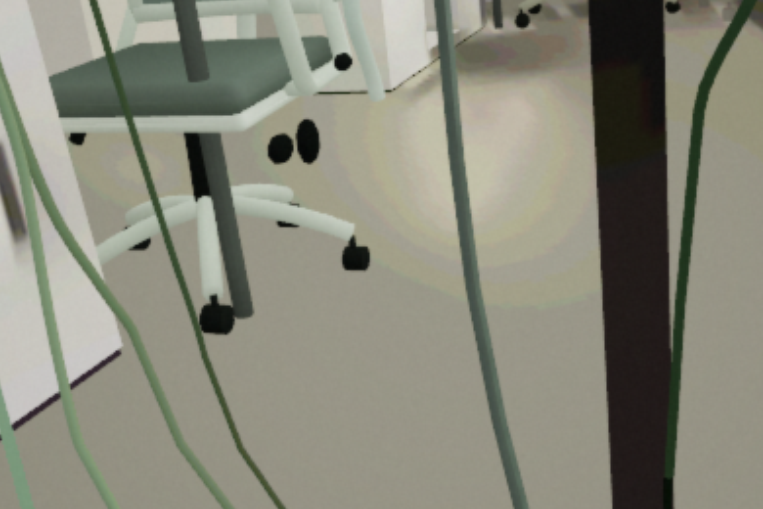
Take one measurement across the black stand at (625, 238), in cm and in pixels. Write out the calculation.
True span ≈ 3.6 cm
Endpoints: (598, 239), (668, 237)
Span in pixels = sqrt((668 - 598)^2 + (239 - 237)^2) = 70 px
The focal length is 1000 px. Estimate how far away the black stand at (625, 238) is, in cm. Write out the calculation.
Depth = focal length * true span / span in pixels = 1000 * 3.6 / 70 = 51.4 cm
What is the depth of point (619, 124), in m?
0.49
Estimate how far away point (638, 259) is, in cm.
51.5
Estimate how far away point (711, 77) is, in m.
0.47
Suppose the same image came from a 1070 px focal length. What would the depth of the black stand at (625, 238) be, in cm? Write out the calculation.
Depth = focal length * true span / span in pixels = 1070 * 3.6 / 70 = 55.0 cm
